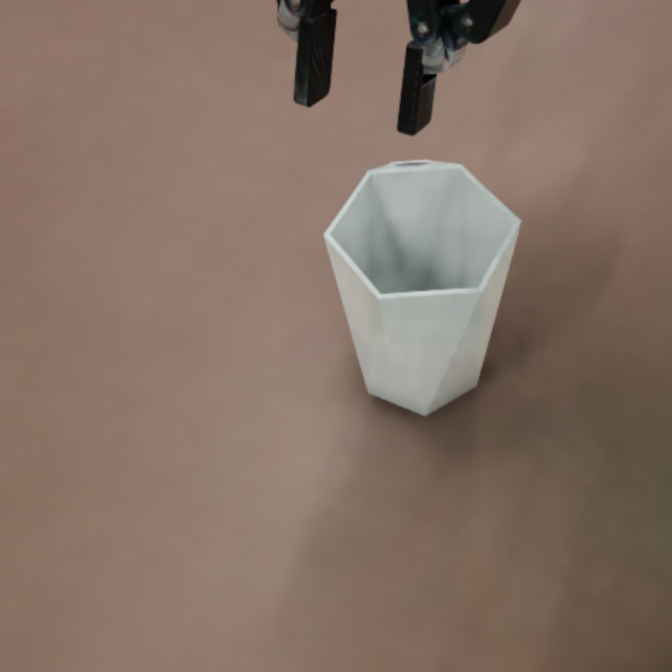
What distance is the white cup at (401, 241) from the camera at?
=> 50.1 centimeters
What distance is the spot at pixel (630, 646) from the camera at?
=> 43.4 centimeters
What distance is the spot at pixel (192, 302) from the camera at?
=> 56.3 centimeters
